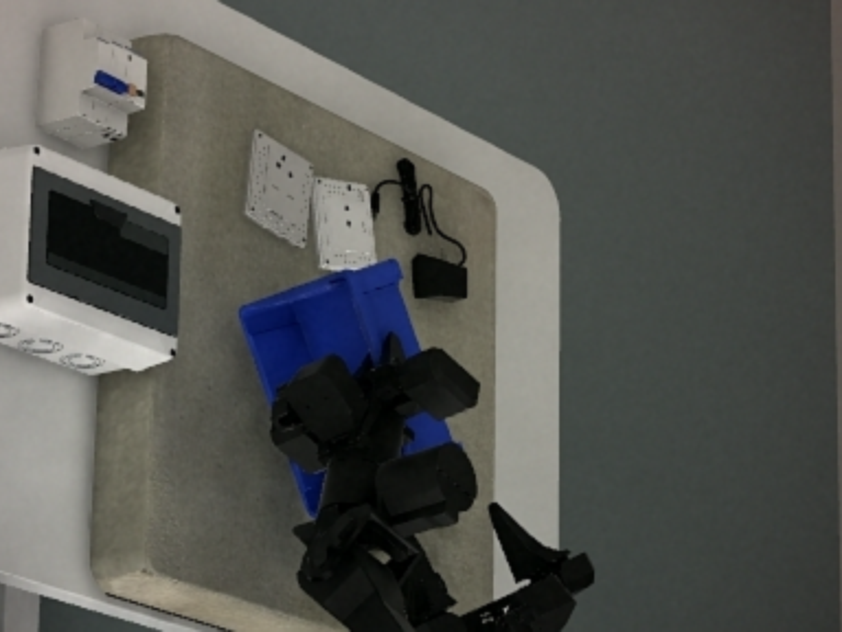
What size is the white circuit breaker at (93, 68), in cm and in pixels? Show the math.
Real size ≈ 10.7 cm
Opposite edges: (88, 146), (96, 24)
Size in the image = √((96 − 88)² + (146 − 24)²) = 122 px
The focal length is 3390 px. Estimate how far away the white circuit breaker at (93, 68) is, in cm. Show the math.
Depth = focal length × real size ÷ size in the image = 3390 × 10.7 ÷ 122 = 297.3 cm
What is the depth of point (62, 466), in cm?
286.6
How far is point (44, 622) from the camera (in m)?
3.827
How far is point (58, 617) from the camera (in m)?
3.846
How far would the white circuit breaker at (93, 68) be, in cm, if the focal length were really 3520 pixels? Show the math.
Depth = focal length × real size ÷ size in the image = 3520 × 10.7 ÷ 122 = 308.7 cm
